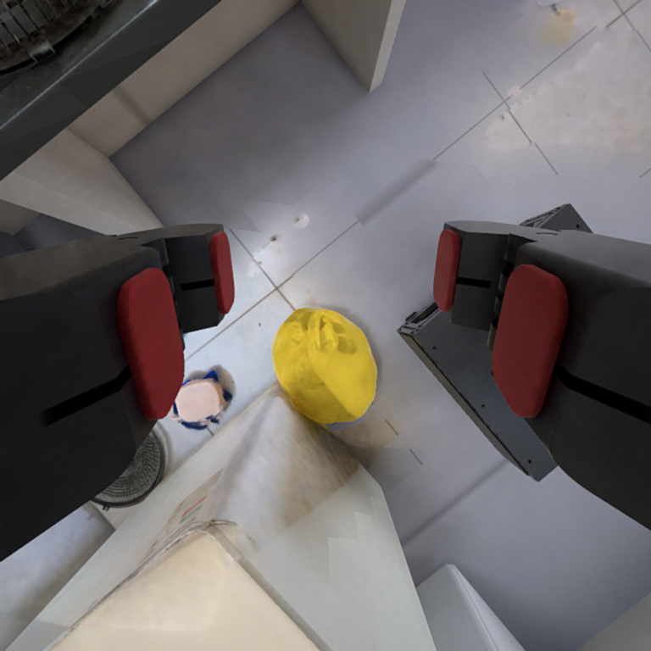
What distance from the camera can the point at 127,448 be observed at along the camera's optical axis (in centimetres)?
6.8

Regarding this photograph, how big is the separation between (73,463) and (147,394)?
0.056 ft

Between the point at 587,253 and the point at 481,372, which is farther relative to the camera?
the point at 481,372

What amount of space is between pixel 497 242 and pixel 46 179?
2.717ft

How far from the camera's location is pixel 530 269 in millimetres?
76

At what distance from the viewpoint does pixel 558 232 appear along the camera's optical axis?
107 mm

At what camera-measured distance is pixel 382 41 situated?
0.963 m

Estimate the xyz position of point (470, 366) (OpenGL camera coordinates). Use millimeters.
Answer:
(372, -105, -839)

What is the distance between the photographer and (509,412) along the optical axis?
850 millimetres

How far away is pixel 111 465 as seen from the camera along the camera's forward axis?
66 millimetres

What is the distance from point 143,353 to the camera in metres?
0.070

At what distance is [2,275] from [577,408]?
111 mm

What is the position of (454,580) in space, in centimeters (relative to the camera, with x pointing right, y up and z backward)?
(46.0, -90.7, -116.7)

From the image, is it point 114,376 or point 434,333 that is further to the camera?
point 434,333

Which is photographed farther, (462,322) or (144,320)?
(462,322)

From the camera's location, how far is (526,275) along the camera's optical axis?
0.077 metres

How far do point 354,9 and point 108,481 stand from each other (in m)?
1.322

